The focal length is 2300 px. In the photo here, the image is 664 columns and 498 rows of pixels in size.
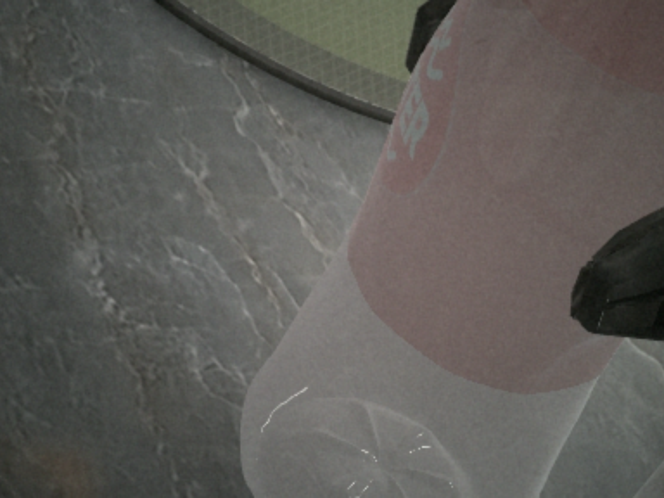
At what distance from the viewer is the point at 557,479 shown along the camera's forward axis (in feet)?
1.63

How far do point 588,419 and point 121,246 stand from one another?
11.5 cm

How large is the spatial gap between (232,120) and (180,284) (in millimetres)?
63

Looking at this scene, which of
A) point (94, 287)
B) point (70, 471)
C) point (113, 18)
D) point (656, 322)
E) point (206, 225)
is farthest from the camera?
point (113, 18)

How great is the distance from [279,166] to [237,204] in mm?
22

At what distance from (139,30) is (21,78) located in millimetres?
44

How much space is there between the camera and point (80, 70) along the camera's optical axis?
51.8cm

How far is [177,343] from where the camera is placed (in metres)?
0.47

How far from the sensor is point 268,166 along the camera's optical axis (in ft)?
1.73

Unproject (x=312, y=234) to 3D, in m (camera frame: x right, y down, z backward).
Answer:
(-0.004, -0.003, -0.516)

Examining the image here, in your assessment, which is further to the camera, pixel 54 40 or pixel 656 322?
pixel 54 40

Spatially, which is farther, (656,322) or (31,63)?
(31,63)

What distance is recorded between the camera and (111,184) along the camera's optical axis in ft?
1.62

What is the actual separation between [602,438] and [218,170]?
0.344 ft

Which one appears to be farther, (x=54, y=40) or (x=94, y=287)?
(x=54, y=40)

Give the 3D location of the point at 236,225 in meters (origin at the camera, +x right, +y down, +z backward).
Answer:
(-0.021, -0.005, -0.505)

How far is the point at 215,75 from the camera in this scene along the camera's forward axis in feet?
1.78

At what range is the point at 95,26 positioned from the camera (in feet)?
1.75

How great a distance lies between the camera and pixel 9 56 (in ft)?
1.67

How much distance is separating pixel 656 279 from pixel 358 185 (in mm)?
181

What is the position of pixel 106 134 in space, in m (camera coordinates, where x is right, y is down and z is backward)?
(-0.050, -0.025, -0.506)

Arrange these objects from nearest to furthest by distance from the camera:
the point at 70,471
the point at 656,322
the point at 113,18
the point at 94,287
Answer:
the point at 656,322 < the point at 70,471 < the point at 94,287 < the point at 113,18

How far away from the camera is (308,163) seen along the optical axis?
0.54 meters
